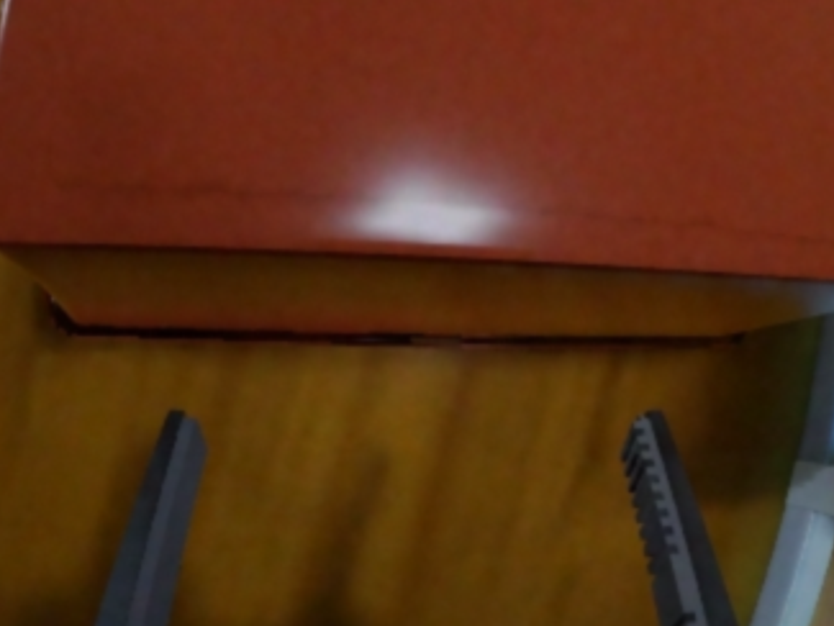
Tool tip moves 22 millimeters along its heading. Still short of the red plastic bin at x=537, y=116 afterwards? Yes
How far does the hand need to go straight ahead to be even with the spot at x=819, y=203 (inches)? 2.3
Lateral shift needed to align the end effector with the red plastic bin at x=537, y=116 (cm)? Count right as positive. +2.8
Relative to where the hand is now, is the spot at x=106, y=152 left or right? left
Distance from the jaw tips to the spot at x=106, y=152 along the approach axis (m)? 0.030
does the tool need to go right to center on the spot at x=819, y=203 Yes
